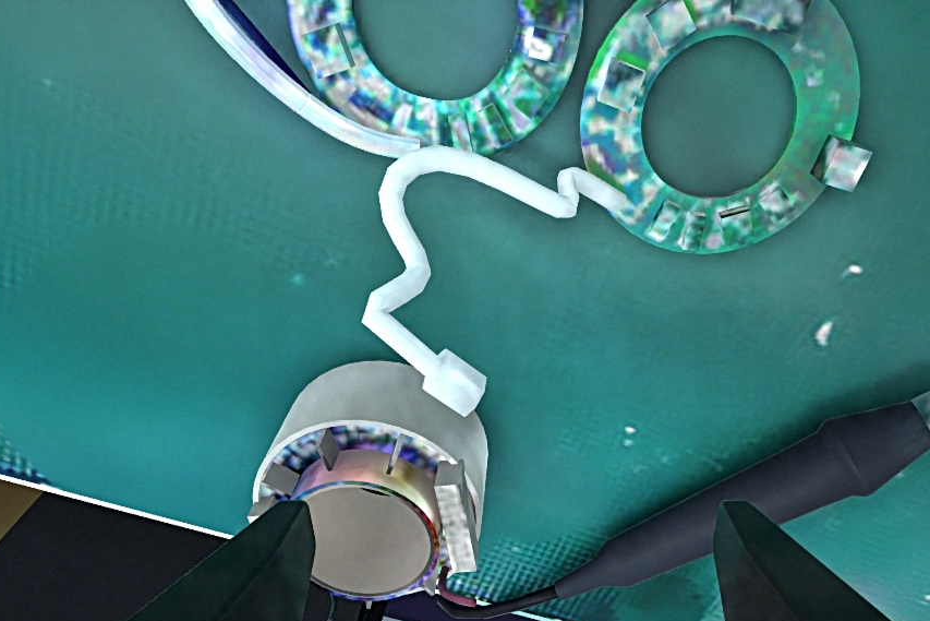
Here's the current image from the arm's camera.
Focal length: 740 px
Left or right: which way must the jaws travel to line up with the black soldering iron near (x=849, y=450)? Answer in a sentence.
Answer:
From the hand's current position, the black soldering iron near (x=849, y=450) is to the right.
To get my fingers lined up with the green ring board near (x=825, y=38), which way and how far do I move sideways? Answer in a sentence.
Answer:
The sideways correction needed to align the end effector with the green ring board near (x=825, y=38) is 62 millimetres right.
How far ahead, along the approach direction, is the black soldering iron near (x=849, y=450) from the gripper fingers? Answer in a sentence.
Answer:
The approach-axis offset between the TCP and the black soldering iron near (x=849, y=450) is 58 millimetres.
Within 36 millimetres, is the end effector aimed at the spot at pixel (x=833, y=202)?
Answer:
No
How far do I shift left or right to line up with the spot at pixel (x=89, y=500)? Answer in a sentence.
Answer:
The lateral shift required before the jaws line up with the spot at pixel (x=89, y=500) is 127 millimetres left.
Distance the end effector must still advance to come level with the spot at pixel (x=833, y=202)? Answer in a sentence.
Answer:
Along the tool axis, the spot at pixel (x=833, y=202) sits beyond the tool tip by 77 millimetres.
Is the spot at pixel (x=166, y=477) positioned to the left or right of the gripper in this frame? Answer in a sentence.
Answer:
The spot at pixel (x=166, y=477) lies to the gripper's left.
